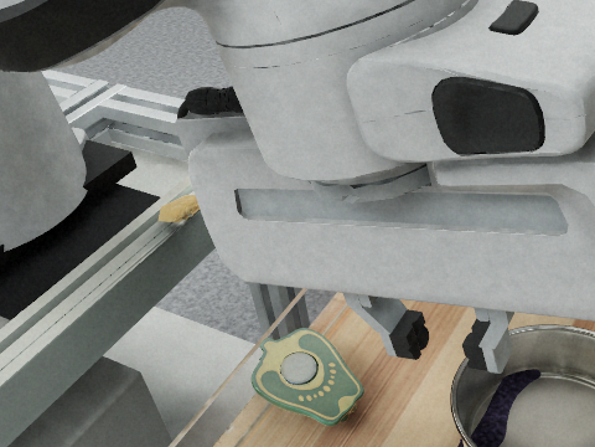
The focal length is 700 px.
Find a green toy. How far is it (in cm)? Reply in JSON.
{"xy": [288, 369], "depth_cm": 35.4}
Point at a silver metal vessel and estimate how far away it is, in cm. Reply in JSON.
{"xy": [580, 391], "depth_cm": 34.7}
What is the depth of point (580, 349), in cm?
34.5
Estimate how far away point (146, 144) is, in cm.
63.2
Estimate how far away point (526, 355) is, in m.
0.35
